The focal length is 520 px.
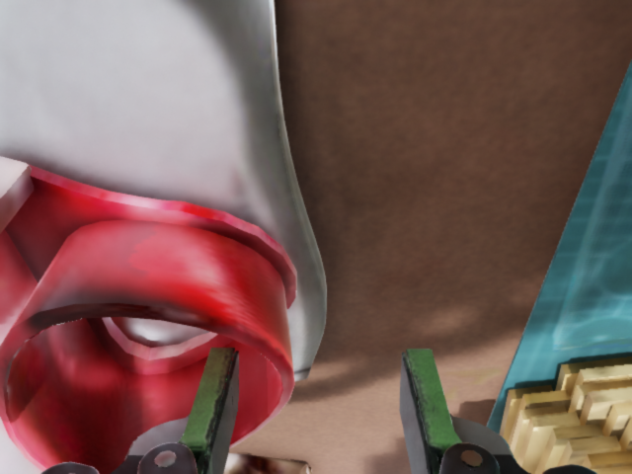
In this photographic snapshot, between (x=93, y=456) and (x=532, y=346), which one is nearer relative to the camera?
(x=93, y=456)

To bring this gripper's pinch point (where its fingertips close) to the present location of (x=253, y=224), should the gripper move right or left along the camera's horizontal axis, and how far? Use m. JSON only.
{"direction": "left", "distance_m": 0.021}

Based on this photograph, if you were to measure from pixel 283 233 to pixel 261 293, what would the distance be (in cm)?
2.5

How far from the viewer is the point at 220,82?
5.62 inches

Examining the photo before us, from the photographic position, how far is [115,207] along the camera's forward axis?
15.5 cm

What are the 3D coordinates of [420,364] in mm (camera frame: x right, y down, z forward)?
(29, 35, 144)

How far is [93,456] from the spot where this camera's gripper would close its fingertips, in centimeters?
8.3

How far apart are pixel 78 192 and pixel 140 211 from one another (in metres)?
0.018

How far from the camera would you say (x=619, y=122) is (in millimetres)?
173

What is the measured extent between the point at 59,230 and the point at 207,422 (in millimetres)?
78

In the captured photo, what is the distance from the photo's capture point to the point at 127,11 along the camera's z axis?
13.3 centimetres

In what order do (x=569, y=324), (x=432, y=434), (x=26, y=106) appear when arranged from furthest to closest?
(x=569, y=324) → (x=26, y=106) → (x=432, y=434)

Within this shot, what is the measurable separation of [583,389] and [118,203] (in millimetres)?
240

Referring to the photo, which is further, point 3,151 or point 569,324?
point 569,324

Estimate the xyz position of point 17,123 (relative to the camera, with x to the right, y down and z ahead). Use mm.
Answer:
(-87, -33, 151)

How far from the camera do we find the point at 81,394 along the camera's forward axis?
0.174 m

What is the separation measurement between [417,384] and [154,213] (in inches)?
3.54

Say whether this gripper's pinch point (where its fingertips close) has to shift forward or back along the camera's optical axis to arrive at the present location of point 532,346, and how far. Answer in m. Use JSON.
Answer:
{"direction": "forward", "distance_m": 0.107}

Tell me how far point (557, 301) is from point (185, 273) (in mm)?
179

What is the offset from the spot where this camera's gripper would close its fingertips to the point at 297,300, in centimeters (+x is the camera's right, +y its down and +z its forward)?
(-0.8, -1.8, 3.7)

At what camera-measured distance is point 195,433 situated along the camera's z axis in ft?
0.396

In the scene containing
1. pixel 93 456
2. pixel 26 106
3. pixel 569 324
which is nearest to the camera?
pixel 26 106

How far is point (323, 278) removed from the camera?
0.661 feet

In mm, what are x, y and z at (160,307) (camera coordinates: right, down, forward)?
(-36, 17, 122)

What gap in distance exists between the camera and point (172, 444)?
11.5 cm

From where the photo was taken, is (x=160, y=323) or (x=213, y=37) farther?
(x=160, y=323)

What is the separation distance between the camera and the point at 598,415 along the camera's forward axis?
265 millimetres
